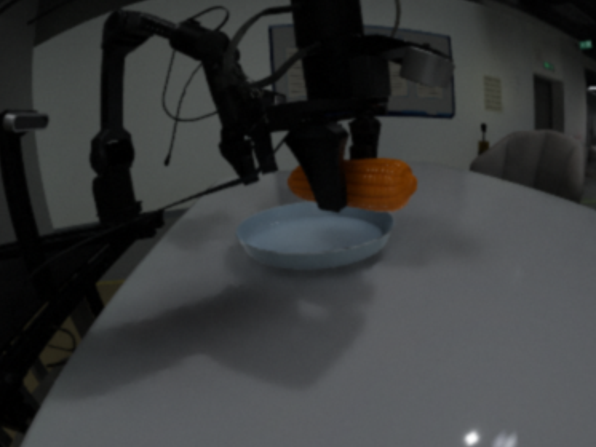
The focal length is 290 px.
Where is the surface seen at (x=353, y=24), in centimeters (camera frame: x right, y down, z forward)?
(4.0, -15.1, 18.1)

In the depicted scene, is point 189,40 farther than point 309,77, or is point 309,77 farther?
point 189,40

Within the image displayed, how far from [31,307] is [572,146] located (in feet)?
4.467

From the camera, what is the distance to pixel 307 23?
0.182 meters

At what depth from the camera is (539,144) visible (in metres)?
0.738

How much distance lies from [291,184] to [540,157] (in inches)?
38.34

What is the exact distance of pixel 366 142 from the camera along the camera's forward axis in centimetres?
26.1

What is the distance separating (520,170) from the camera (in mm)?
801

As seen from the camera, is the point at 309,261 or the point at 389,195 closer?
the point at 389,195

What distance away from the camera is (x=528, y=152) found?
775mm

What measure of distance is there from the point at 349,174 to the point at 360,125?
0.056m

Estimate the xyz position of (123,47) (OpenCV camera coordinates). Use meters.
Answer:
(-0.363, -0.364, 0.446)

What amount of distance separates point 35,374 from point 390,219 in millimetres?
1077

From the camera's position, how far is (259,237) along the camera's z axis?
1.136ft

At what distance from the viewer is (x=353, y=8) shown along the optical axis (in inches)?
6.93

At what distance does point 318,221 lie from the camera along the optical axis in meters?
0.386
